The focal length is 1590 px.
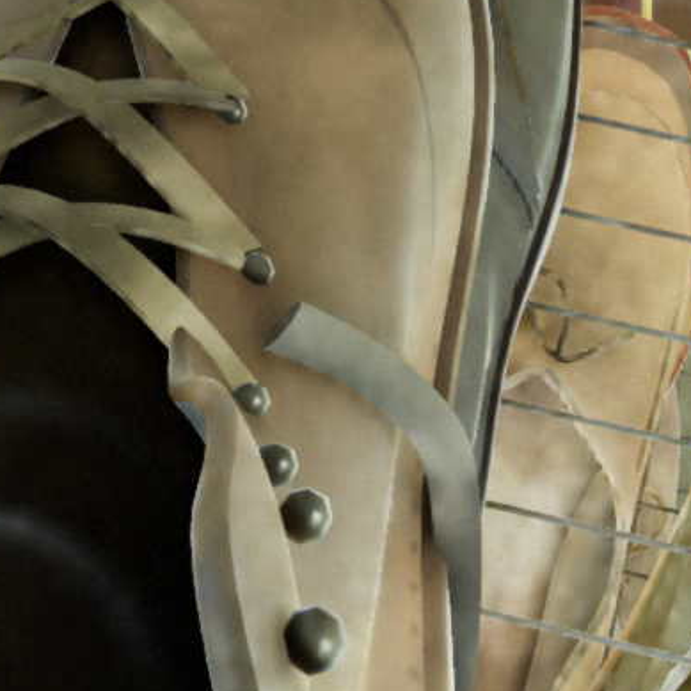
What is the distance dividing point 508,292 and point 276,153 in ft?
0.528

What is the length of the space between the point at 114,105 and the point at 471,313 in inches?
6.25

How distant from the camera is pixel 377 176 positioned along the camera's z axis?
0.725ft

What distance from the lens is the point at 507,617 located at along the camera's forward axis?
1.307ft

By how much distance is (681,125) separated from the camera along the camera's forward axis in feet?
2.059

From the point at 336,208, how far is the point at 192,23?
3.2 cm

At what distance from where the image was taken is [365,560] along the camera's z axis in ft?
0.618

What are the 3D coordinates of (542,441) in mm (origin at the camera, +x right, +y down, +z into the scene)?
(74, 36, 592)

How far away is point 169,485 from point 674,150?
456mm

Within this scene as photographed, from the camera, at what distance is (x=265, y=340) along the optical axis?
0.606 feet

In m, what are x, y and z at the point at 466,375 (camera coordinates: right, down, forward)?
(0.026, 0.007, 0.342)

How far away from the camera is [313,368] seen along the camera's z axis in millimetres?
191

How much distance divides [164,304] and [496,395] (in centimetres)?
20.9

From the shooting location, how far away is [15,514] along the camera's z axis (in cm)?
16.0

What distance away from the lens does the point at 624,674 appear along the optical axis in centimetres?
55.9

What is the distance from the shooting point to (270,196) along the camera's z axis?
0.203 metres

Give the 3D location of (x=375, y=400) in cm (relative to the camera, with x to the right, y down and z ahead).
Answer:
(0.4, 0.7, 20.2)
